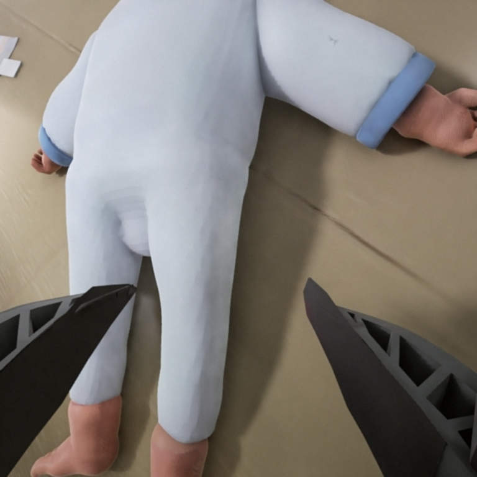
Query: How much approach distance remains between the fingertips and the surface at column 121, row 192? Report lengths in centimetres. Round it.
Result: 10 centimetres.
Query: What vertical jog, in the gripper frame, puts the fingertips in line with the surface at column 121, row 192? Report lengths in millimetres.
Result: Up by 32 millimetres.
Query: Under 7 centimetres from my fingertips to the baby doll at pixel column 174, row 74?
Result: No.
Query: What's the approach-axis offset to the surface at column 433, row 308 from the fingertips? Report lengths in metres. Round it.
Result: 0.04 metres.
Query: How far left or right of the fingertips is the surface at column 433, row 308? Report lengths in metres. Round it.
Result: Right by 0.14 metres.
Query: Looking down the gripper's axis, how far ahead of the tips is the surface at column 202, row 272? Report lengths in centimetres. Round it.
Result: 5 centimetres.
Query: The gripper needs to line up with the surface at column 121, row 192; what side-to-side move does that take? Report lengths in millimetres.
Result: Left by 75 millimetres.
